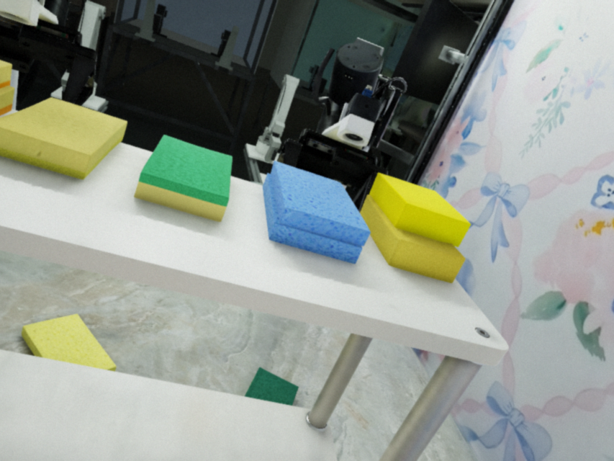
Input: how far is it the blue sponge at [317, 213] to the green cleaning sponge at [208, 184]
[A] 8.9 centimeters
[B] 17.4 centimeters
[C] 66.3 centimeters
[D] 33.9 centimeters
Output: [A] 8.9 centimeters
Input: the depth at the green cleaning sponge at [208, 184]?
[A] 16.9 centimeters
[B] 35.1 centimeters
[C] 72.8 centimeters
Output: [B] 35.1 centimeters
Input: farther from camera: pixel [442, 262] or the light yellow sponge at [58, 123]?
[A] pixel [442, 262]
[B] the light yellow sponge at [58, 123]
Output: [A] pixel [442, 262]
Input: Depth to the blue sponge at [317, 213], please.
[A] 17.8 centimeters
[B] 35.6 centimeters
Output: [B] 35.6 centimeters
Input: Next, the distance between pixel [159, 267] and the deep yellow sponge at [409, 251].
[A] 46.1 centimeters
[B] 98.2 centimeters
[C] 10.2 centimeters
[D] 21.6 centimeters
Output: [D] 21.6 centimeters
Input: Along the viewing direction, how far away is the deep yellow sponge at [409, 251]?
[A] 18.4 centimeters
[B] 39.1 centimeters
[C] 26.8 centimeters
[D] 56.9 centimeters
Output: [B] 39.1 centimeters
